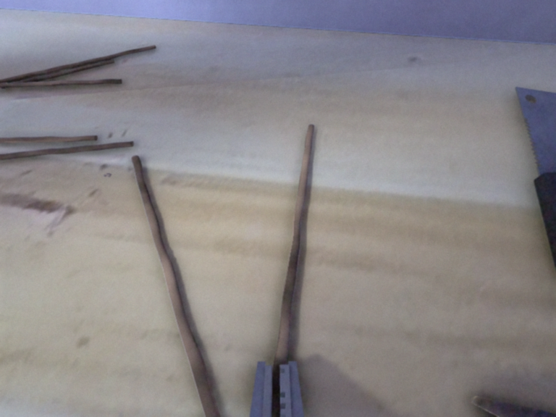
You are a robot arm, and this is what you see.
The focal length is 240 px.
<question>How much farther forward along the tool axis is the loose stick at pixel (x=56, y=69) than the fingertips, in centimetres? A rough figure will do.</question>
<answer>About 21 centimetres</answer>
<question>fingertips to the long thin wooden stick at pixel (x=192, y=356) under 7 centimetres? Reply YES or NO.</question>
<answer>YES</answer>
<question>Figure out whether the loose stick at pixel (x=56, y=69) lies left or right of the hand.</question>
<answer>Left</answer>
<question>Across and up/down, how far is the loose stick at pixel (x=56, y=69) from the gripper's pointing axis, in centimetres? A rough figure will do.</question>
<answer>Left by 24 centimetres; up by 17 centimetres</answer>
